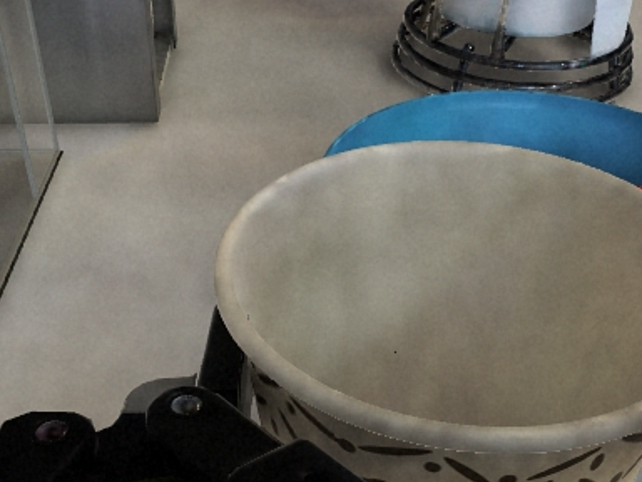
Measured point to point, the spot at (504, 240) and the black wire holder near (616, 57) are 38 centimeters apart.
Measured point to point, the spot at (502, 213) and the spot at (91, 161) are 32 centimeters apart.
Measured point to point, the spot at (457, 131) and the spot at (385, 231) are 21 centimeters apart.
Measured point to point, the spot at (609, 263) and the spot at (268, 54) are 45 centimeters apart.
Behind the spot at (502, 213), at a greater camera distance, sits the black wire holder near (616, 57), by 33 centimeters.
Given the spot at (609, 263) and the spot at (457, 131), the farther one from the lens is the spot at (457, 131).
Depth comparison of the spot at (268, 54) and the spot at (91, 161): the farther is the spot at (268, 54).
